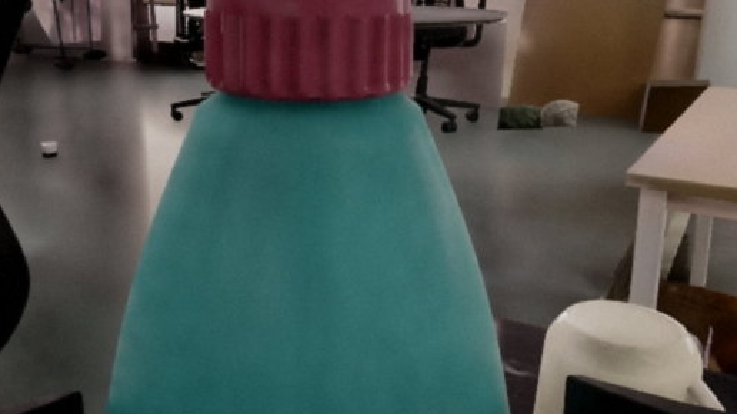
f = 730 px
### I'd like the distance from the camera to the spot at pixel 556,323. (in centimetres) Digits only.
40.4

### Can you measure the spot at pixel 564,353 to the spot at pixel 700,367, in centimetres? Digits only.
6.7

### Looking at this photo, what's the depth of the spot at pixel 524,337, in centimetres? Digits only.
58.2

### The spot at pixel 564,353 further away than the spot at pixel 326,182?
yep

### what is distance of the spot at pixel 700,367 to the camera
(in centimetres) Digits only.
37.7

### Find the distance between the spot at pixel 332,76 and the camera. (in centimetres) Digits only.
9.7

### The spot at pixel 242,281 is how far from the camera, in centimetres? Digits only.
9.7

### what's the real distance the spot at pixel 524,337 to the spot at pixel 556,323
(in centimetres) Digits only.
18.3

